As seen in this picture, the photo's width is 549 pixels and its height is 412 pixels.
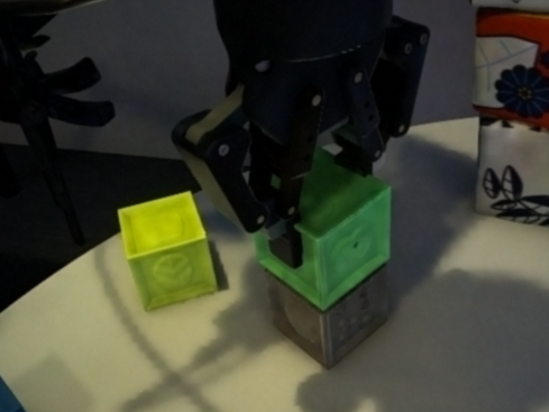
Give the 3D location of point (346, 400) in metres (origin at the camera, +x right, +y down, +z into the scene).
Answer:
(0.043, 0.116, 0.405)

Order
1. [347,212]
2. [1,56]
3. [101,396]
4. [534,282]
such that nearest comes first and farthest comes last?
[347,212], [101,396], [534,282], [1,56]

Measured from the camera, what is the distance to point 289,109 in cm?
29.4

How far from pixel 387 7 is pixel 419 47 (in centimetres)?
6.5

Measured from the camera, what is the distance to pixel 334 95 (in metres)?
0.31

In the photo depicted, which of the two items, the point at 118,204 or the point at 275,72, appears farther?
the point at 118,204

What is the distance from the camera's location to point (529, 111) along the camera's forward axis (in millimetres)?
448

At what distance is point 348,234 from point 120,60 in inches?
57.95

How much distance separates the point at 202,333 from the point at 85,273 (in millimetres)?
116

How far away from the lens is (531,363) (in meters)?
0.41

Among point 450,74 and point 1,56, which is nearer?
point 1,56

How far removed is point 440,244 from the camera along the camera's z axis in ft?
1.62

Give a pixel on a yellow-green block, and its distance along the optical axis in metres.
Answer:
(148, 235), 0.461 metres

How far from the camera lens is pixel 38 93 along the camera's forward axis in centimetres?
66.1

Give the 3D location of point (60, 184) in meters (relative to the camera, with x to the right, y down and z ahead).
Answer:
(-0.225, -0.022, 0.714)

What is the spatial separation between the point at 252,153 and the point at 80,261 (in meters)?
0.25

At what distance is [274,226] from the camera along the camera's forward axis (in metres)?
0.33

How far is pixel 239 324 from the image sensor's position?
0.46 metres
